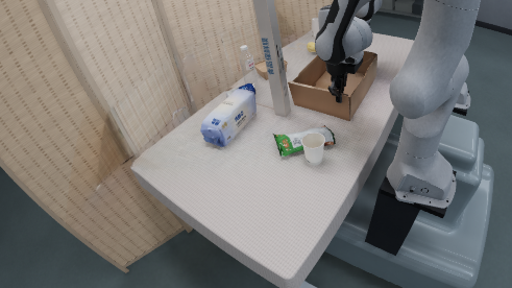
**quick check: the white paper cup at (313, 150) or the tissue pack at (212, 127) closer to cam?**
the white paper cup

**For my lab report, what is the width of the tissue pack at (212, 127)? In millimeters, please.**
~124 millimeters

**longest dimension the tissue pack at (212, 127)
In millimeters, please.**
~257 millimeters

